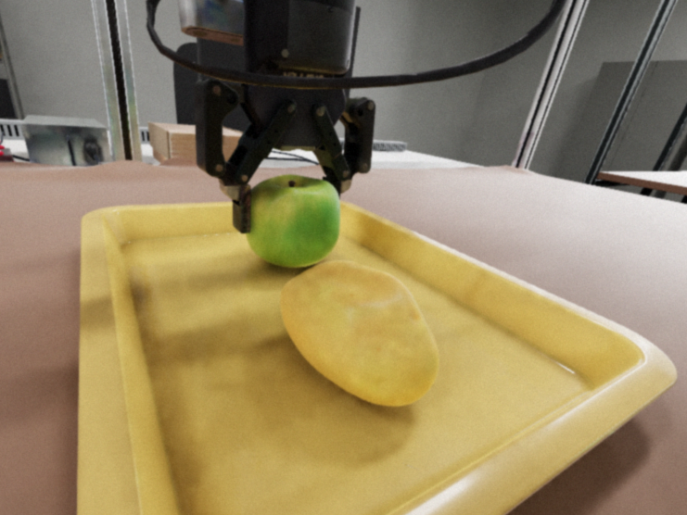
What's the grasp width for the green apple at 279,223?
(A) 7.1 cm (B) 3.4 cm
(A) 7.1 cm
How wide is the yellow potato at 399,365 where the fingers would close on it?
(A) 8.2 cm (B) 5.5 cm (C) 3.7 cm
(B) 5.5 cm
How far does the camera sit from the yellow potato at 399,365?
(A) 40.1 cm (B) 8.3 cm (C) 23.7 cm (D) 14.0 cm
(D) 14.0 cm
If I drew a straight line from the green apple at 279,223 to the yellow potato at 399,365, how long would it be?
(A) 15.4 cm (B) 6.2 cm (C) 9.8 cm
(A) 15.4 cm
